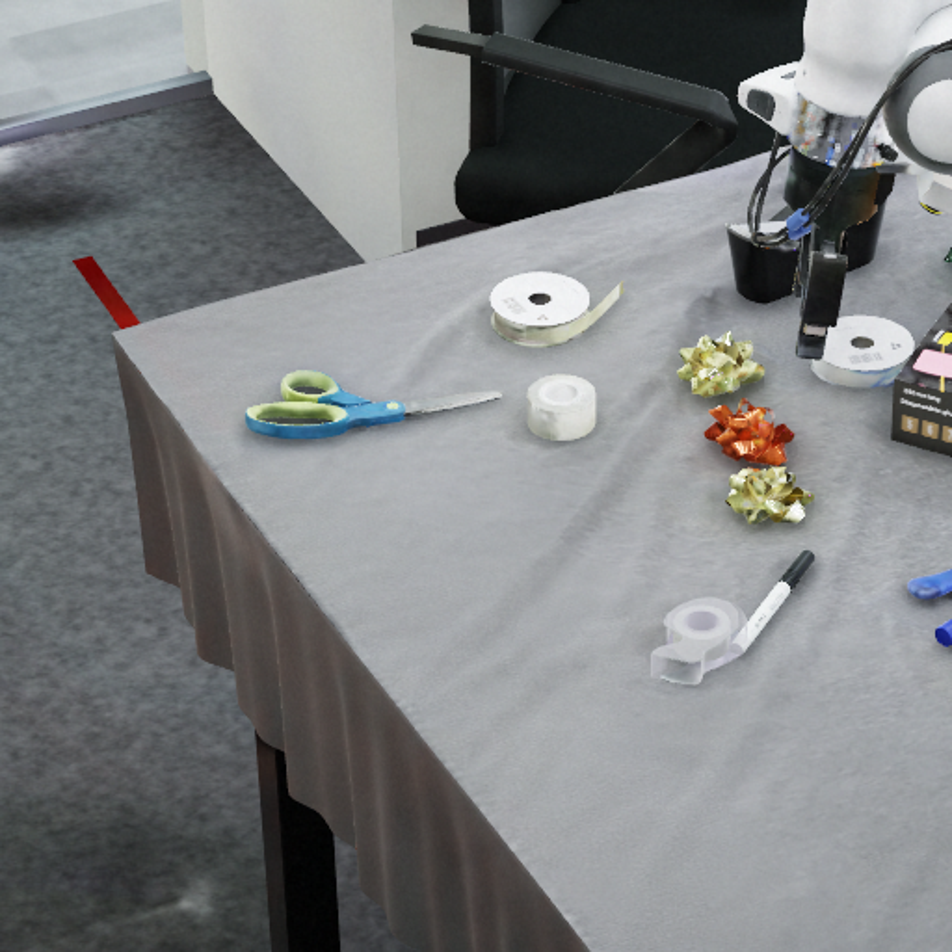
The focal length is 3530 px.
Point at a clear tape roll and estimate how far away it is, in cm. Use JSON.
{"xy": [718, 620], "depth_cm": 252.3}
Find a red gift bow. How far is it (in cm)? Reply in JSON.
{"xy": [759, 445], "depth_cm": 271.1}
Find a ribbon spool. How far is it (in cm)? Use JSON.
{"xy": [530, 296], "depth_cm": 290.5}
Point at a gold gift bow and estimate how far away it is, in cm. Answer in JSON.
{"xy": [714, 363], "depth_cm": 279.6}
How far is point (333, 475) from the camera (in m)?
2.727
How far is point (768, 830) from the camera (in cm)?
236.7
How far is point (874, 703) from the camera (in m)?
2.477
